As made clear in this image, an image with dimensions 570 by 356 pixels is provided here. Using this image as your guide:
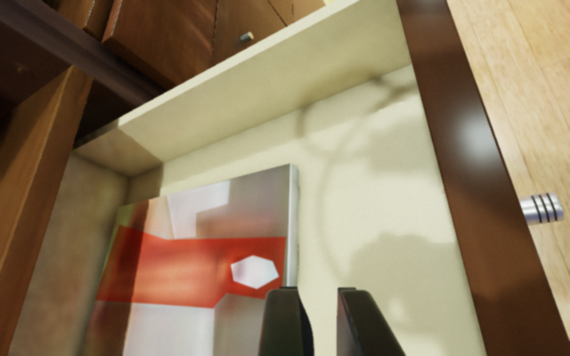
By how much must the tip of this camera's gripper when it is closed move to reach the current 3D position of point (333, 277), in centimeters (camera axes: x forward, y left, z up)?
(14.6, -2.5, -3.1)

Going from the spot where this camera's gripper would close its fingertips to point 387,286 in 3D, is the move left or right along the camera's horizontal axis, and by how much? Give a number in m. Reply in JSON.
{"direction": "right", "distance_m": 0.054}

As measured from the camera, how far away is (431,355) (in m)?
0.174

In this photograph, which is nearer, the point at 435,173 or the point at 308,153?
the point at 435,173

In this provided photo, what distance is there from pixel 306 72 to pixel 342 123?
47 millimetres

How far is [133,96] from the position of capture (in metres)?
0.328

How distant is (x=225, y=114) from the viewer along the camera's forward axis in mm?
297

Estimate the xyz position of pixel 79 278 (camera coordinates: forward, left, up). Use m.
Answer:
(0.322, 0.196, -0.096)

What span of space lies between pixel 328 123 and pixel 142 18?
0.224 metres

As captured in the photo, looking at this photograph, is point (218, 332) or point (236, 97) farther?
point (236, 97)

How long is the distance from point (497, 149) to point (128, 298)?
30.5cm

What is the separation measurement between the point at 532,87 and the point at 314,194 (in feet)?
4.005

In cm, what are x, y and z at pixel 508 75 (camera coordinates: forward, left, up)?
(117.5, -78.1, 35.9)

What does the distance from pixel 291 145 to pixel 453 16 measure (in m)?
1.449

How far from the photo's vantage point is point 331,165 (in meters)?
0.252

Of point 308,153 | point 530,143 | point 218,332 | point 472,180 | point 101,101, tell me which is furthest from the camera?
point 530,143

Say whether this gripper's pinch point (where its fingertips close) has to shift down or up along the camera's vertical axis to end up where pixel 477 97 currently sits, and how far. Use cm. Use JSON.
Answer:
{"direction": "up", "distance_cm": 5.8}

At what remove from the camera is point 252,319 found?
0.731ft

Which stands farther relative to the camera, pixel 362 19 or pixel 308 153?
pixel 308 153

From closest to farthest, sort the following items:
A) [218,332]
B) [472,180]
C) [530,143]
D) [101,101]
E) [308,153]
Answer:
[472,180] < [218,332] < [308,153] < [101,101] < [530,143]

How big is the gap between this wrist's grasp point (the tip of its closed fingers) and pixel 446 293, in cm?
13.8

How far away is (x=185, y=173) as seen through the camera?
0.344 meters

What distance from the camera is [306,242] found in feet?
0.783

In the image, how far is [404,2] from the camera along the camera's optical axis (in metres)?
0.132

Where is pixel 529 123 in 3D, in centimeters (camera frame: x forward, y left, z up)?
(108.3, -78.5, 17.6)

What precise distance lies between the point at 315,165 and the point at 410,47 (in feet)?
0.473

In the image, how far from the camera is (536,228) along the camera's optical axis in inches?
38.14
